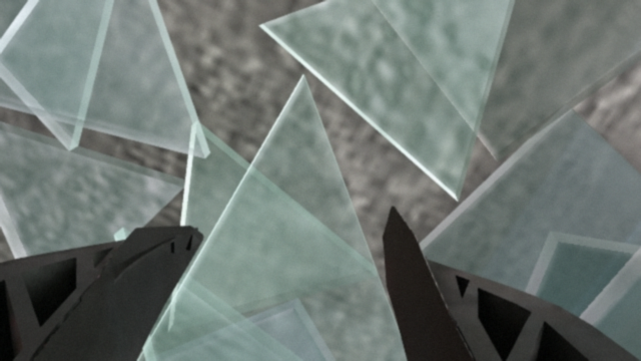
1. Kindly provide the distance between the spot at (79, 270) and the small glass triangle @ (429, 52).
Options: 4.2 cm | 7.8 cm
7.8 cm
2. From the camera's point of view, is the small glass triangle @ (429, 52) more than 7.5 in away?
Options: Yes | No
No
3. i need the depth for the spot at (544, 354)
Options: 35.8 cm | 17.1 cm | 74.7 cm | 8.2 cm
8.2 cm
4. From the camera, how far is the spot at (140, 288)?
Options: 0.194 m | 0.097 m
0.097 m
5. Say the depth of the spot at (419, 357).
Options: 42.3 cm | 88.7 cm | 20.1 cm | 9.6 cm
9.6 cm
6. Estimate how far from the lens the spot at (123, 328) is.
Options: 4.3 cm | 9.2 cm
9.2 cm
